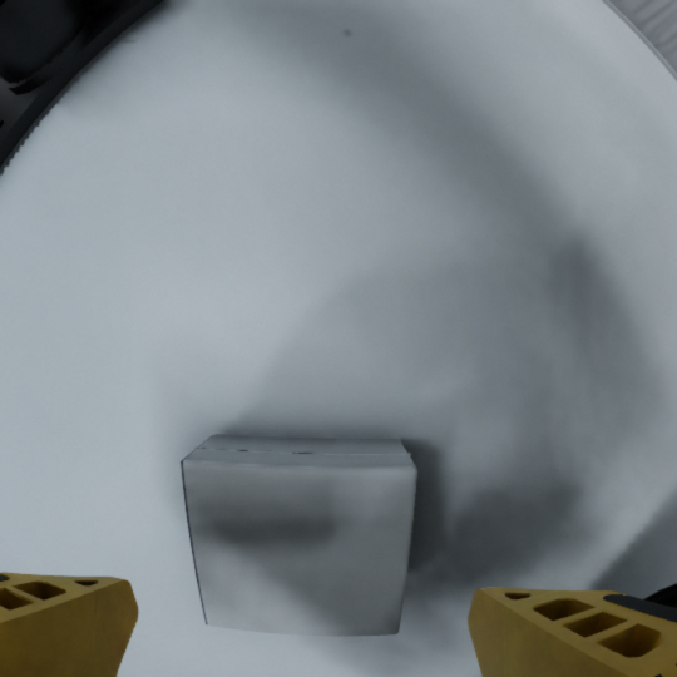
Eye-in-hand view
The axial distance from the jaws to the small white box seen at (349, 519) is 1.1 inches.
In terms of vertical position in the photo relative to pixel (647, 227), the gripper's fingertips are further down.
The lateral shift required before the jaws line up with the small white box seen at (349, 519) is 0.6 inches right.
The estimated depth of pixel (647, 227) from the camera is 5.2 inches.
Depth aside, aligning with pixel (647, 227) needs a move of 6.7 inches right and 5.2 inches up.
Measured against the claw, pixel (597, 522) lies right.
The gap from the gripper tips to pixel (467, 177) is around 6.5 inches.
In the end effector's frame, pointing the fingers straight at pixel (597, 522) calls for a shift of 5.7 inches right and 0.7 inches down.
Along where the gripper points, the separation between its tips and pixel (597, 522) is 2.4 inches.
